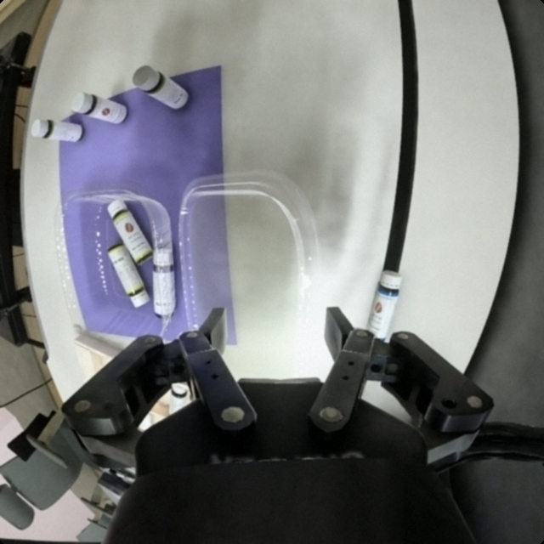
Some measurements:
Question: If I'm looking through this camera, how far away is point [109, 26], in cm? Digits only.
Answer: 20.5

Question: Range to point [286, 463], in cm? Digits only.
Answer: 2.8

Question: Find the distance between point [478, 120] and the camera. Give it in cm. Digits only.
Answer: 19.7

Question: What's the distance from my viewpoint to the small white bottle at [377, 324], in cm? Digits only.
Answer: 26.4

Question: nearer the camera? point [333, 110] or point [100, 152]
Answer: point [333, 110]

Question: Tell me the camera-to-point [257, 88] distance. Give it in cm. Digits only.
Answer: 22.5

